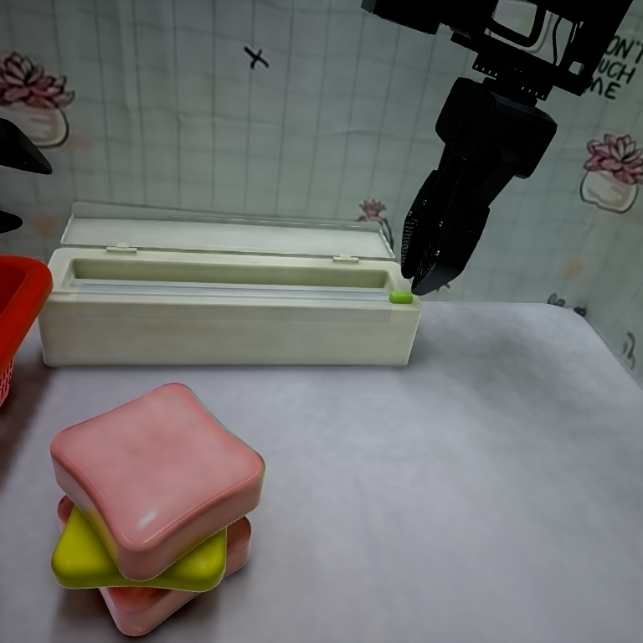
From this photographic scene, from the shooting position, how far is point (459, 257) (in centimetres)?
44.7

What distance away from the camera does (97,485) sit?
287mm

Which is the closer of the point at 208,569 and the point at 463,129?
the point at 208,569

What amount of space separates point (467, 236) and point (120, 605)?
344 millimetres

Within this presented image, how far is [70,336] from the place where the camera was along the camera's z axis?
46.8cm

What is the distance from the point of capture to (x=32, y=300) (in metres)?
0.387

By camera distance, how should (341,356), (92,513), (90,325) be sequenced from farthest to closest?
(341,356)
(90,325)
(92,513)

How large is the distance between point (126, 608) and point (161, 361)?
237 millimetres

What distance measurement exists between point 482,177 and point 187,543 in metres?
0.319

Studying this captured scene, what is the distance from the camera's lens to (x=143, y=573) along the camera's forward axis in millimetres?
275

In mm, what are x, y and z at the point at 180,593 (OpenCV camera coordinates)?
(-81, 157, 320)

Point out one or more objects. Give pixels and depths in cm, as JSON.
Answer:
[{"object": "pink block", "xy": [144, 504], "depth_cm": 28.1}]

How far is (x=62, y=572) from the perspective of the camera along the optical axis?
28.7 centimetres

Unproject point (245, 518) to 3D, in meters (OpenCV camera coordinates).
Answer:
(-0.048, 0.125, 0.352)

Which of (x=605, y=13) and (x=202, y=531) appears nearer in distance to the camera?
(x=202, y=531)

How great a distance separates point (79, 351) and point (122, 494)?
0.229m

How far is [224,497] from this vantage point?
29.4cm

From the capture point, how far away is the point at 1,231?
1.714ft
